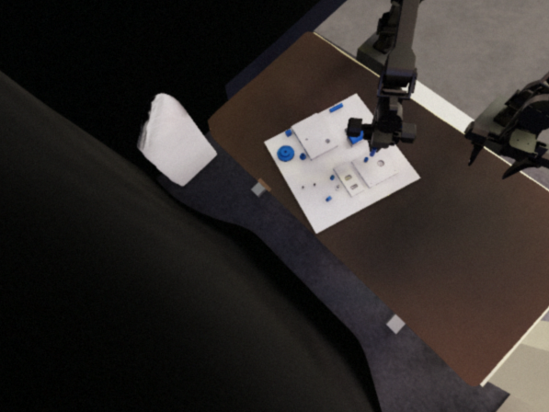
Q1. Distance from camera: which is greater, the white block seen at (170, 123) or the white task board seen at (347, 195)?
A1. the white block

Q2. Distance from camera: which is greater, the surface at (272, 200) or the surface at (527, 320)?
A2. the surface at (272, 200)

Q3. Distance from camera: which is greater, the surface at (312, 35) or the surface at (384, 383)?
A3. the surface at (384, 383)

